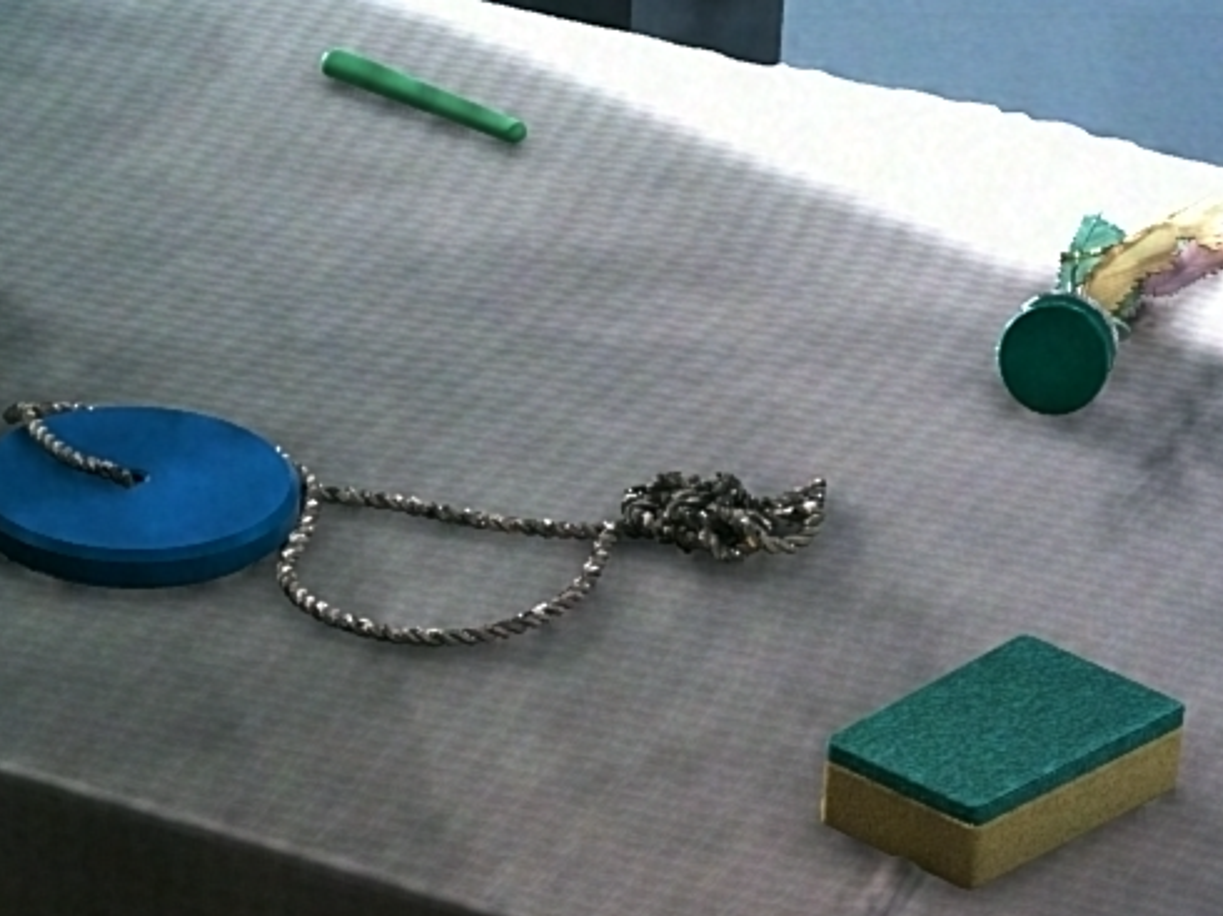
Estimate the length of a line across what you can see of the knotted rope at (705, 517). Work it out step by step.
Real size ≈ 6.3 cm
Edges: (626, 517), (823, 517)
Size in the image = 823 − 626 = 197 px
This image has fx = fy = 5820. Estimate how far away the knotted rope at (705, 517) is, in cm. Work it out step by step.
Distance from the camera = focal length × real size / size in the image = 5820 × 6.3 / 197 = 186.1 cm
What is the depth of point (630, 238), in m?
2.052
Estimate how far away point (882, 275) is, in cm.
203.5
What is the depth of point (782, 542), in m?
1.829
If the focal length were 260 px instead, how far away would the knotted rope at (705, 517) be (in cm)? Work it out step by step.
Distance from the camera = focal length × real size / size in the image = 260 × 6.3 / 197 = 8.3 cm
